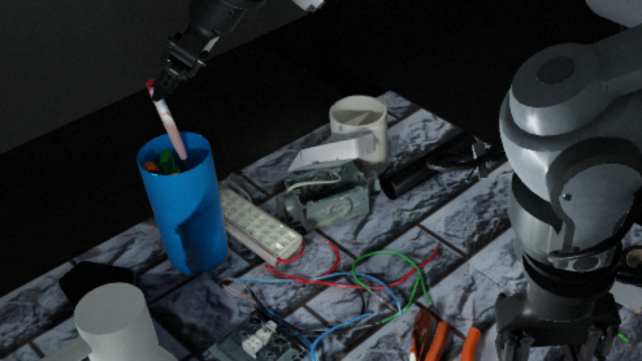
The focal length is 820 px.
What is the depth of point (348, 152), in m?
1.075
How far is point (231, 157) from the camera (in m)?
2.418
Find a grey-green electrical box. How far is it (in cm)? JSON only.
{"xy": [335, 201], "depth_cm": 106.9}
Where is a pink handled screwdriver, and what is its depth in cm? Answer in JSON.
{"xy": [181, 151], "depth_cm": 94.4}
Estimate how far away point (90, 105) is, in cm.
258.9
